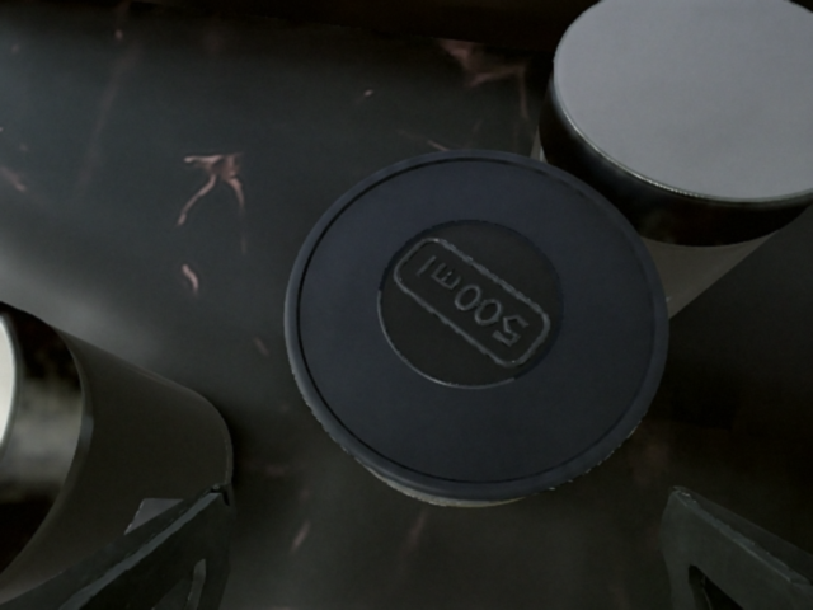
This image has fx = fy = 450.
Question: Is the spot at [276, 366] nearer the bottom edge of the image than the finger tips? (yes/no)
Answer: No

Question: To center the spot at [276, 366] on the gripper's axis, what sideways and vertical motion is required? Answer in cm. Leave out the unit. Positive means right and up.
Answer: (-7.3, -3.1)

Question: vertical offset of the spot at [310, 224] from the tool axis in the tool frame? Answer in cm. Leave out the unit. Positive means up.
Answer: +2.4

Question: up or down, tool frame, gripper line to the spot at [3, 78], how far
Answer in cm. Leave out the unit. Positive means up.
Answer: +10.3

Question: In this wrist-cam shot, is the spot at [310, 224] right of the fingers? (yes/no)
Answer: No

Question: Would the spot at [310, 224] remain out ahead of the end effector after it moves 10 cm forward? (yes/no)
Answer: Yes

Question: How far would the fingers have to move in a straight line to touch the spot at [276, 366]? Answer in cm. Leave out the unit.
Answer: 13.6

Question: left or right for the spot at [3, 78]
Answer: left

